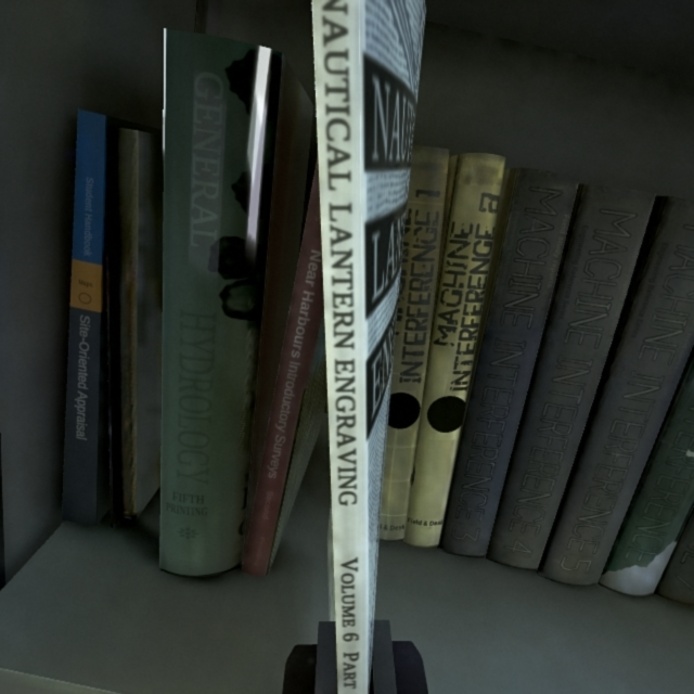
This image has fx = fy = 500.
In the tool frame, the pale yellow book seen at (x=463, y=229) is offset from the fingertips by 6.3 centimeters to the right, 10.6 centimeters up and 17.7 centimeters forward.
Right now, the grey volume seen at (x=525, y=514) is 23.7 centimeters from the gripper tips.
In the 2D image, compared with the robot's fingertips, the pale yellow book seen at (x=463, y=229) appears higher.
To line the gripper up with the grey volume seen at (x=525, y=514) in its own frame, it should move 11.7 centimeters to the right and 7.9 centimeters down.
